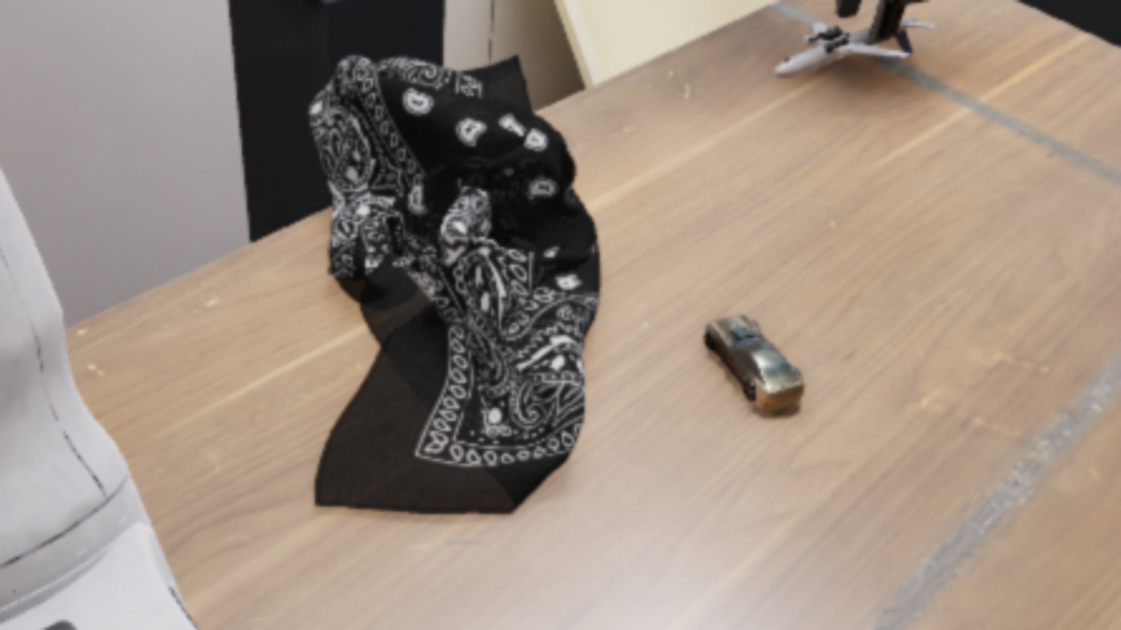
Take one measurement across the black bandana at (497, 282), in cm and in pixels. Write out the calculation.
Actual size ≈ 16.4 cm
Endpoints: (340, 286), (599, 281)
Size in the image = √((599 - 340)² + (286 - 281)²) = 259 px
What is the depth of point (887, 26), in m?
1.06
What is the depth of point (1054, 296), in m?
0.90
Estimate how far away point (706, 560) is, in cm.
69.0
